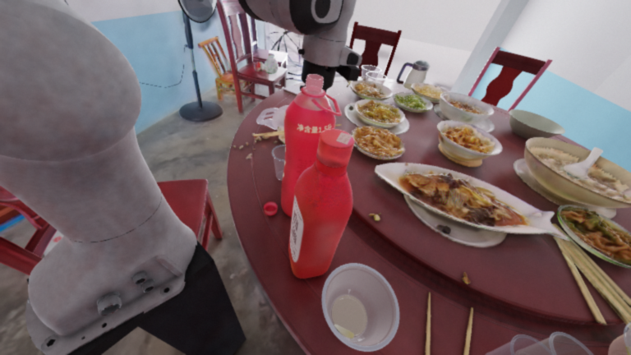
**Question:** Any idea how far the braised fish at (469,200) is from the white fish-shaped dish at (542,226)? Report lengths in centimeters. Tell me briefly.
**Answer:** About 17.3 centimetres.

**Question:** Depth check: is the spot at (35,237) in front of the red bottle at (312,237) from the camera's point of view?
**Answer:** No.

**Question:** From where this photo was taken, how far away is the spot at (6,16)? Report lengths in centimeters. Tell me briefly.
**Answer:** Roughly 10.5 centimetres.

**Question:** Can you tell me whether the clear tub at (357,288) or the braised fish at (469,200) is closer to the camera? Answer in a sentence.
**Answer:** The clear tub is closer to the camera.

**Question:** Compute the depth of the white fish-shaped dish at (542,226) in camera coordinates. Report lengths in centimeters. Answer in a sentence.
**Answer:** I'd estimate 52.3 centimetres.

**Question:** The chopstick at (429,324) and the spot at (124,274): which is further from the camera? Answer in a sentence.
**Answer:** That would be the chopstick at (429,324).

